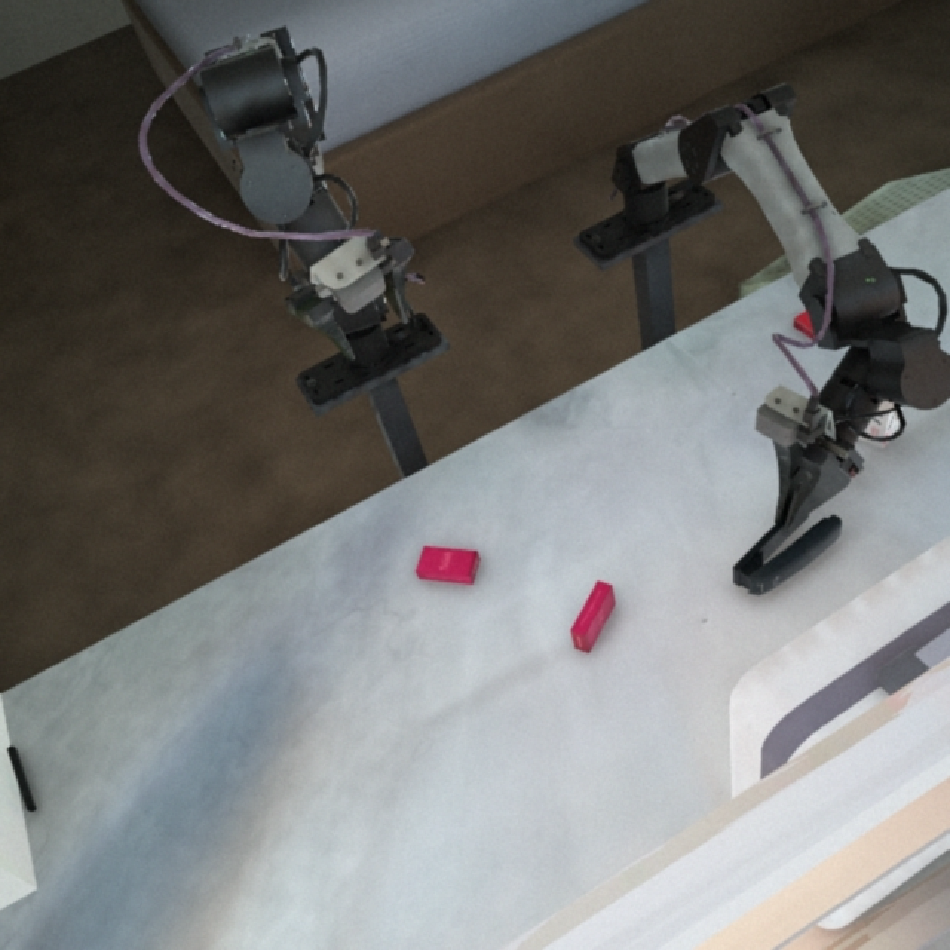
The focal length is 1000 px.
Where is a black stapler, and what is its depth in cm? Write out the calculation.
Pixel: (806, 551)
Endpoints: (768, 531), (804, 567)
Span in the image = √((804 − 768)² + (567 − 531)²) = 51 px
True span ≈ 5.2 cm
Depth = focal length × true span ÷ span in the image = 1000 × 5.2 ÷ 51 = 102.0 cm
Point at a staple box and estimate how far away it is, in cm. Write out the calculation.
Pixel: (454, 564)
Endpoints: (418, 561), (477, 568)
Span in the image = √((477 − 418)² + (568 − 561)²) = 59 px
True span ≈ 7.0 cm
Depth = focal length × true span ÷ span in the image = 1000 × 7.0 ÷ 59 = 118.6 cm
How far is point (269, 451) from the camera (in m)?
2.206
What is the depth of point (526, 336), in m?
2.273
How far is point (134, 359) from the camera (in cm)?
252.1
